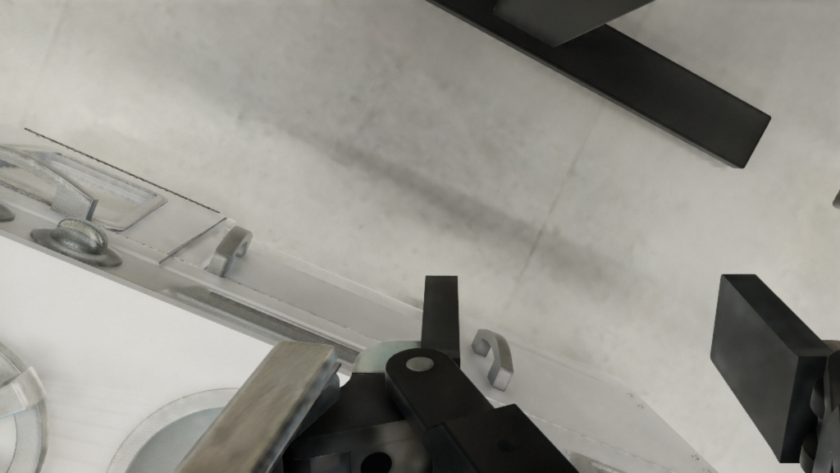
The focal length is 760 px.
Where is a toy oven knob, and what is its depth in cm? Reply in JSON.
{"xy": [78, 232], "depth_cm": 49.1}
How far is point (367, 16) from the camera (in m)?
0.87
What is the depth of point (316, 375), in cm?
11.2
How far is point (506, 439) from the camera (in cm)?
9.6
